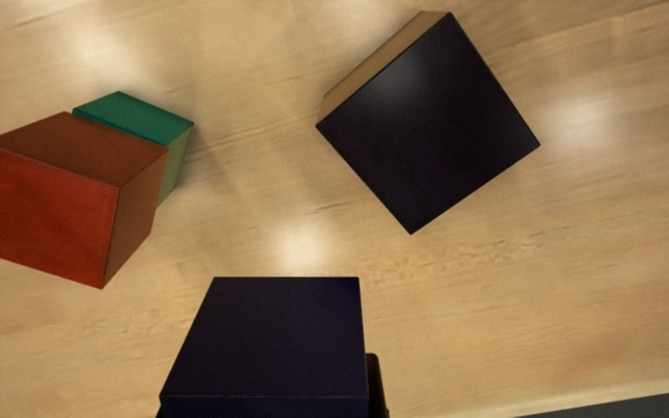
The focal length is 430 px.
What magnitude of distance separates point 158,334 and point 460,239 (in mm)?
223

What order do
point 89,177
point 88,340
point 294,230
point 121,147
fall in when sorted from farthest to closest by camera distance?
point 88,340, point 294,230, point 121,147, point 89,177

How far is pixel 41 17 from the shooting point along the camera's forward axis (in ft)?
0.74

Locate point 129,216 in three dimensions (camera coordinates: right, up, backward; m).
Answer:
(-0.087, -0.003, -0.184)

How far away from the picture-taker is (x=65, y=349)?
0.32 metres

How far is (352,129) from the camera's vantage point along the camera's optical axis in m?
0.18

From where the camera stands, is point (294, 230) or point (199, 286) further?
point (199, 286)

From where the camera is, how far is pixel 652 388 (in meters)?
0.32

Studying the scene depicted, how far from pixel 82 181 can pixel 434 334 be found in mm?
241

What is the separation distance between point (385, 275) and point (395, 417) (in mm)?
135

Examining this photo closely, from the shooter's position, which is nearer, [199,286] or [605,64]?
[605,64]

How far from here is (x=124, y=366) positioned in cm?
32.9

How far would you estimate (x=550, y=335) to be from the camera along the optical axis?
0.997 ft

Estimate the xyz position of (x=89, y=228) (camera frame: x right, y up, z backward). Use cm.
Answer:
(-9.6, -0.8, -16.9)

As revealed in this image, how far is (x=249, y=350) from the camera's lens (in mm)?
114

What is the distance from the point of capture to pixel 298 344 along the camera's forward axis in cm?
11.6

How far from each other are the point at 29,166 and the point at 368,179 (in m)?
0.13

